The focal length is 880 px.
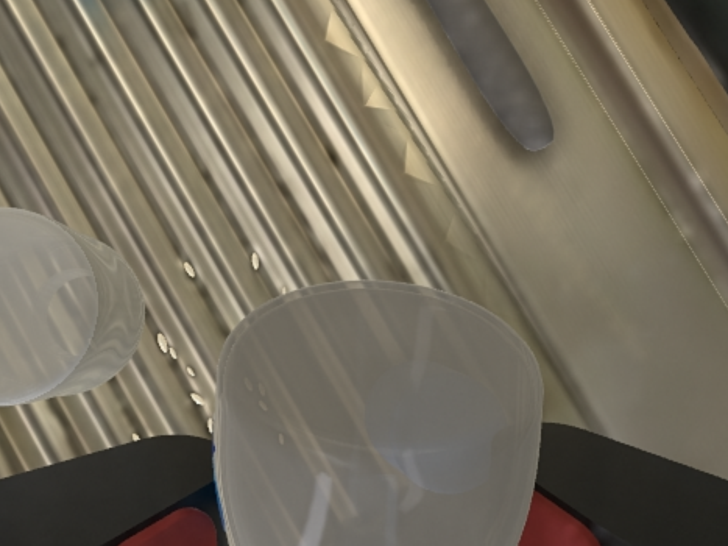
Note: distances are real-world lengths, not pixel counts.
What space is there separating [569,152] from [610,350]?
0.257 feet

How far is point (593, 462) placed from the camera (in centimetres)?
18.1

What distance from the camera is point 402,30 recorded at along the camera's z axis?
348mm

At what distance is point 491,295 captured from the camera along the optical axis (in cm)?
34.5

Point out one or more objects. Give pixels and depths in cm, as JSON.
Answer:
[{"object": "clear plastic bottle", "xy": [426, 456], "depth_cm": 13.2}]

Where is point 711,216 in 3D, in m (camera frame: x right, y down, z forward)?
(0.128, -0.021, 0.336)

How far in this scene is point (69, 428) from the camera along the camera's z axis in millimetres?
328

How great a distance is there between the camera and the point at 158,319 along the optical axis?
33.3cm

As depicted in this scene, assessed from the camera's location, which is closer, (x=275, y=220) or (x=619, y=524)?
(x=619, y=524)

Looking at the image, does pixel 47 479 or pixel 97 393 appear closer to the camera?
pixel 47 479

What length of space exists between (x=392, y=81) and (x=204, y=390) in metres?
0.141

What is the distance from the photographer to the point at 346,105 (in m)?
0.344

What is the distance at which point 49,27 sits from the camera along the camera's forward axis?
1.112 feet

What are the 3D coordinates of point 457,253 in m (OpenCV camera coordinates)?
(0.036, -0.008, 0.344)

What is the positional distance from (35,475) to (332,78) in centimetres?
21.7

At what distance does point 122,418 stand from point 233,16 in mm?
163

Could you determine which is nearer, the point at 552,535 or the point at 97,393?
the point at 552,535

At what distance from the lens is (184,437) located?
0.186 metres
